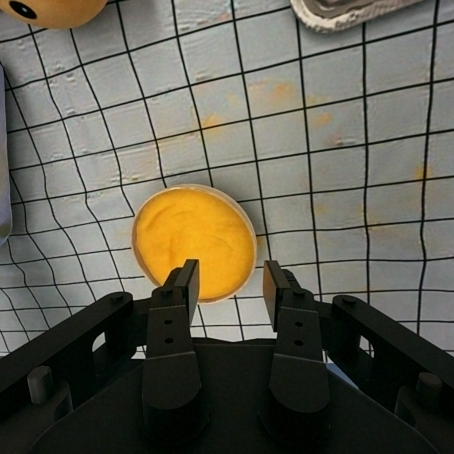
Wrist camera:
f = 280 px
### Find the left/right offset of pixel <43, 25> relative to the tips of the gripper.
Seen from the wrist camera, pixel <43, 25> is offset from the fingertips by 13.5 cm to the left.

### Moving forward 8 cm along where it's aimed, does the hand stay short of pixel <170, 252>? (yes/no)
Yes.

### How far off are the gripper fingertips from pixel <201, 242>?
Straight-line range from the fingertips to pixel <201, 242>: 10.6 cm.

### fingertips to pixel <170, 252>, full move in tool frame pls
Using the gripper's own axes, the move from the fingertips to pixel <170, 252> is 5.9 cm to the left, 2.4 cm down and 11.5 cm forward.

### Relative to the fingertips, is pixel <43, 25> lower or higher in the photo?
In the photo, pixel <43, 25> appears higher than the fingertips.

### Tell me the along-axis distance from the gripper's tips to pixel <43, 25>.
The approach-axis offset between the TCP and pixel <43, 25> is 8.5 cm.

